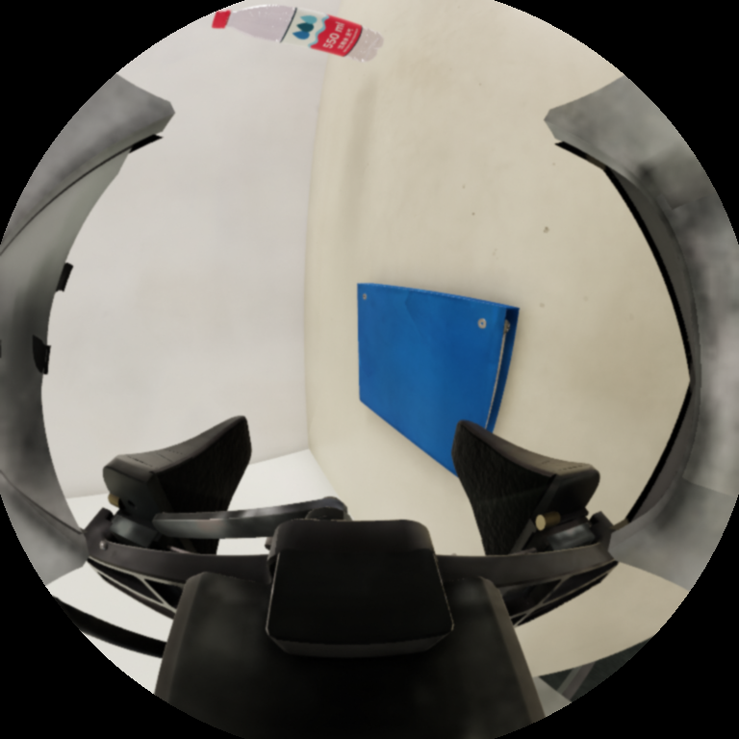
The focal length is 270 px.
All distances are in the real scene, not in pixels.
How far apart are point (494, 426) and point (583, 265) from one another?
13.7 centimetres

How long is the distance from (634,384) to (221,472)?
0.694 ft

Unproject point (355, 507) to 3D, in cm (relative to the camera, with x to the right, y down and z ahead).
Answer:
(-2.8, 27.5, 48.7)

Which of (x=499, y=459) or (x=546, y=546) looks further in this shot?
(x=499, y=459)

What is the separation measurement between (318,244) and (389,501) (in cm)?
43.1

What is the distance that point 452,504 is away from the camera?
0.820 feet

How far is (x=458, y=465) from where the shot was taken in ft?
0.38

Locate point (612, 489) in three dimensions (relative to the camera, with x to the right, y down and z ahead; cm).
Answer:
(15.8, 7.8, 11.1)

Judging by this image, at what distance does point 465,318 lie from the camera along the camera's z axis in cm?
18.1

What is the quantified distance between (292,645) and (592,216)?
20.0 cm

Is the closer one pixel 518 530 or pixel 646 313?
pixel 518 530

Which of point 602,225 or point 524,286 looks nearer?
point 602,225

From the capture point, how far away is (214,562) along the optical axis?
33 millimetres

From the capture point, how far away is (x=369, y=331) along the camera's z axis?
0.971ft

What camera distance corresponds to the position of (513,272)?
0.525ft

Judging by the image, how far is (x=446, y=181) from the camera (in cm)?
18.5

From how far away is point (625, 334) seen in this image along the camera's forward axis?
0.10 metres

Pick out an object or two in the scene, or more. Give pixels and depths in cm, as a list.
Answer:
- blue binder [451,361]: 20.2 cm
